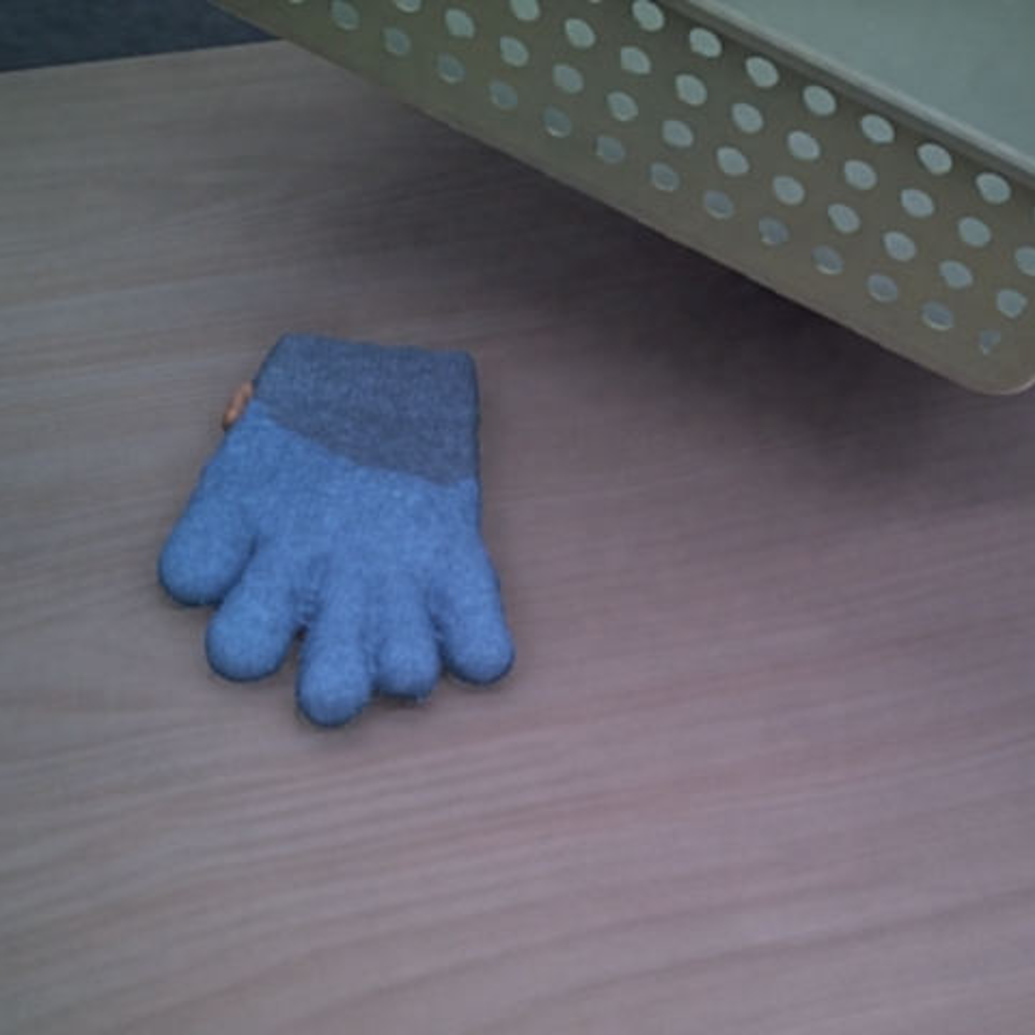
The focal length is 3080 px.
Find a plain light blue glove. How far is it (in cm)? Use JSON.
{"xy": [350, 516], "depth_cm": 75.8}
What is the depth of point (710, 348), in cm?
85.3
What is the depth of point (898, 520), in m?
0.812
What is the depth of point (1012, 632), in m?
0.786
